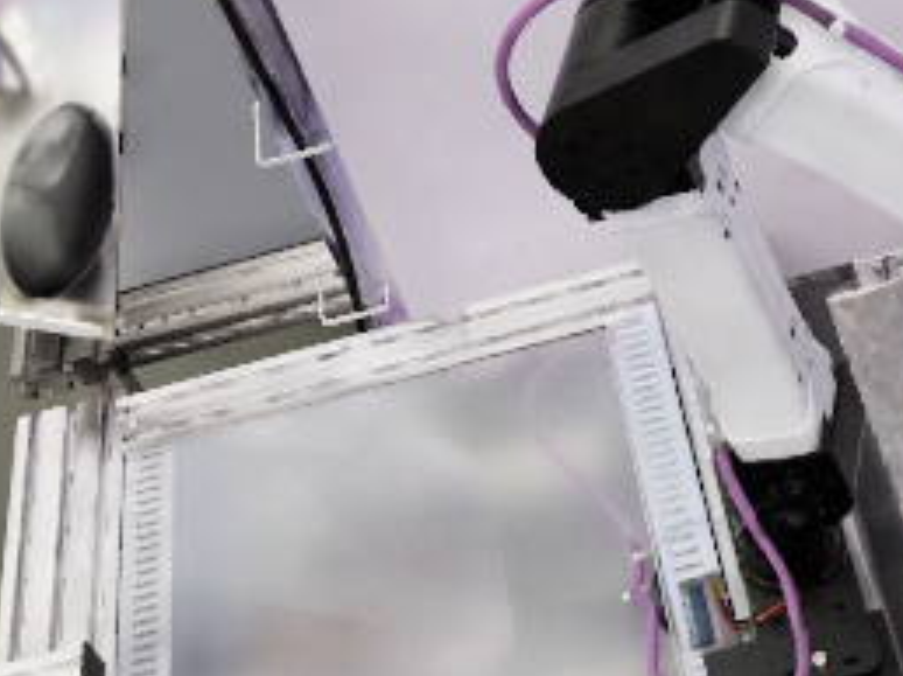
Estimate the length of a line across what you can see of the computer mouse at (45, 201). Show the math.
Real size ≈ 5.5 cm
Edge pixels: (0, 201), (114, 201)
Size in the image = 114 - 0 = 114 px
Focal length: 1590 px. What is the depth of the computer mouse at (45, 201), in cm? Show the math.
Distance = focal length * real size / size in the image = 1590 * 5.5 / 114 = 76.7 cm
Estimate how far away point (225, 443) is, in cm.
118.2
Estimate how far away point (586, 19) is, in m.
0.73
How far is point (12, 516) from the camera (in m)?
1.19
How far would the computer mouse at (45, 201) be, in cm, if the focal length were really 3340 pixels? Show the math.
Distance = focal length * real size / size in the image = 3340 * 5.5 / 114 = 161.1 cm
